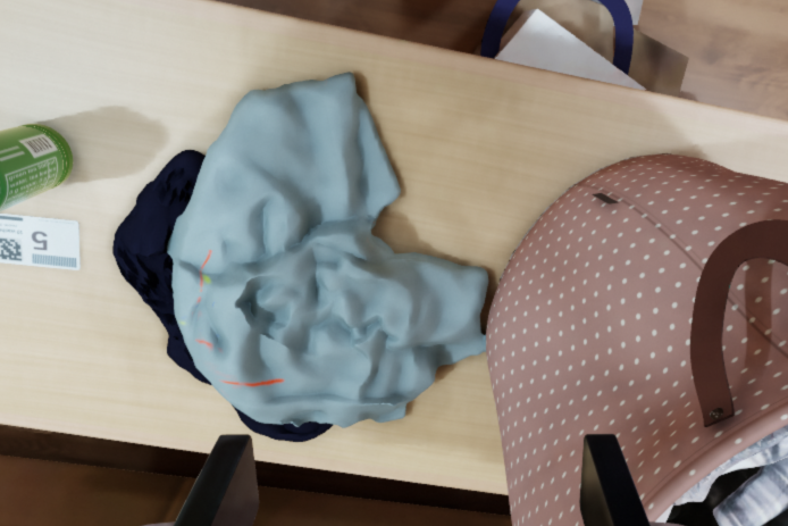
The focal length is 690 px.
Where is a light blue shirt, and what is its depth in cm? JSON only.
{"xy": [287, 273], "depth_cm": 62.6}
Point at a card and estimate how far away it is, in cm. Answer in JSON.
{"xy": [63, 247], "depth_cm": 70.8}
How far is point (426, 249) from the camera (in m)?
0.731
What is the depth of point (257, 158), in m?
0.650
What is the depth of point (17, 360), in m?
0.745
